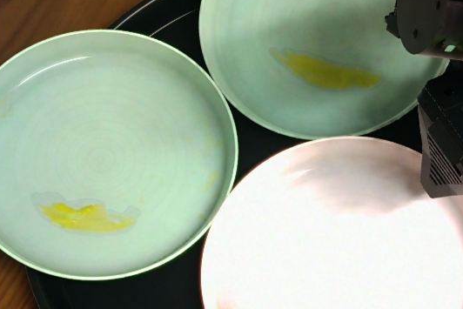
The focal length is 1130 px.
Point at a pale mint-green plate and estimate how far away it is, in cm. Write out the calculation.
Pixel: (144, 152)
Edges: (114, 30), (114, 278)
Size in pixels = 278 - 30 = 248 px
Actual size ~ 17.8 cm
Distance from the camera = focal length * actual size / size in pixels = 1130 * 17.8 / 248 = 81.1 cm
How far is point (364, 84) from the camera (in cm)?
79.5
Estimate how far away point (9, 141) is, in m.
0.77
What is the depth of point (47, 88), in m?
0.79
